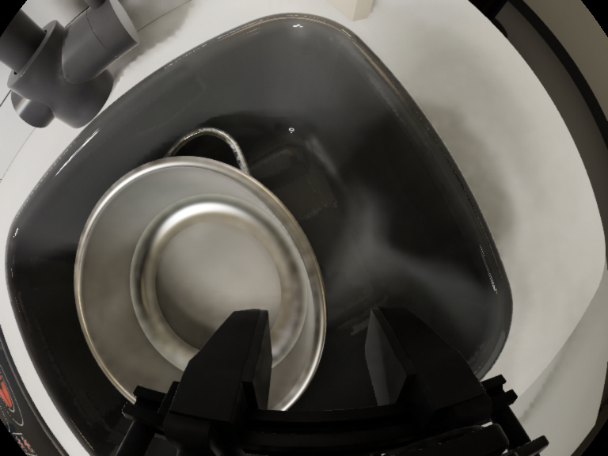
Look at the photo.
What distance separates the faucet at pixel column 85, row 81 from the camera? Don't use digits.
Sixty-three millimetres
distance camera the spot at pixel column 65, row 252
Don't use digits.
One hundred twelve millimetres
I need to know which of the tap lever at pixel column 114, row 32 and the spot at pixel column 74, row 366 is farther from the camera.
The spot at pixel column 74, row 366
How far away from the viewer does the spot at pixel column 229, row 213 sit? Don't use digits.
One hundred thirty-five millimetres
